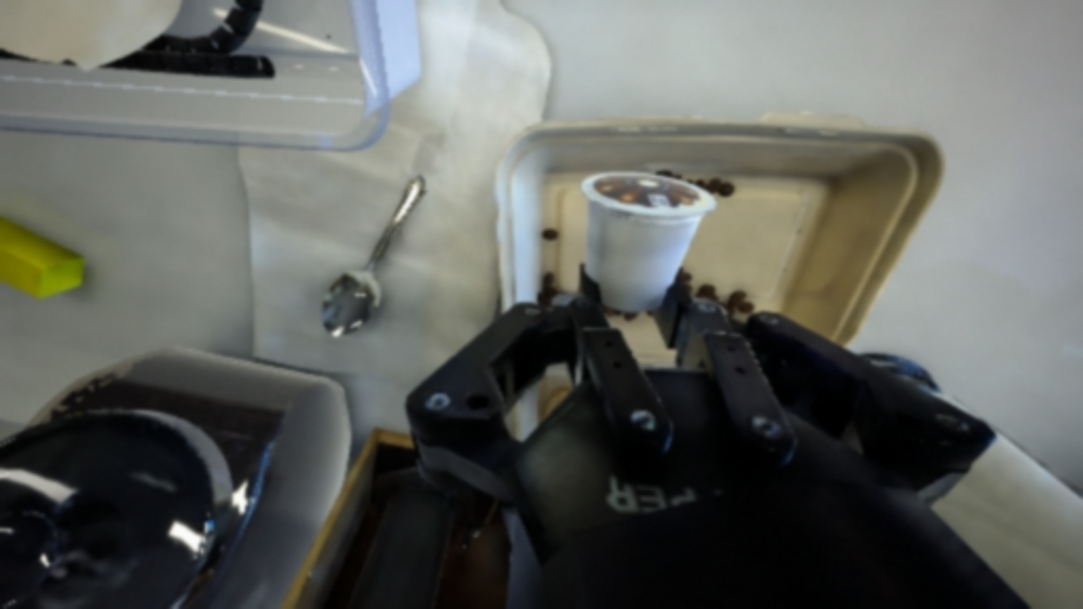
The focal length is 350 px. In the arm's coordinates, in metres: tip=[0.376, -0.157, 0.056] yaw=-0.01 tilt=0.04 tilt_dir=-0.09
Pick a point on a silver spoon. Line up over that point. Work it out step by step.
Silver spoon: pixel (339, 318)
Where the gripper would land: (598, 227)
Offset right in the picture ≈ -0.196 m
Offset up in the picture ≈ -0.072 m
Picture right, in the arm's axes = (cos(yaw), sin(yaw)) = (cos(-0.01), sin(-0.01)) = (1.000, -0.010)
Picture up, in the arm's axes = (-sin(yaw), cos(yaw)) = (0.010, 1.000)
Move = offset right × picture right + offset up × picture up = -0.196 × (1.000, -0.010) + (-0.072) × (0.010, 1.000) = (-0.197, -0.070) m
New position = tip + move = (0.376, -0.157) + (-0.197, -0.070) = (0.179, -0.227) m
Distance to move = √((-0.197)² + (-0.070)²) = 0.209 m
Lined up before moving (within 0.02 m)? 0.209 ≥ 0.02, so no
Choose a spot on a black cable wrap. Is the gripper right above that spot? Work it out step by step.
Black cable wrap: pixel (229, 64)
Where the gripper would land: (598, 227)
Offset right in the picture ≈ -0.203 m
Offset up in the picture ≈ 0.090 m
Picture right, in the arm's axes = (cos(yaw), sin(yaw)) = (cos(-0.01), sin(-0.01)) = (1.000, -0.010)
Picture up, in the arm's axes = (-sin(yaw), cos(yaw)) = (0.010, 1.000)
Move = offset right × picture right + offset up × picture up = -0.203 × (1.000, -0.010) + 0.090 × (0.010, 1.000) = (-0.202, 0.092) m
New position = tip + move = (0.376, -0.157) + (-0.202, 0.092) = (0.174, -0.065) m
Distance to move = √((-0.202)² + 0.092²) = 0.222 m
Lined up (within 0.02 m)? 0.222 ≥ 0.02, so no
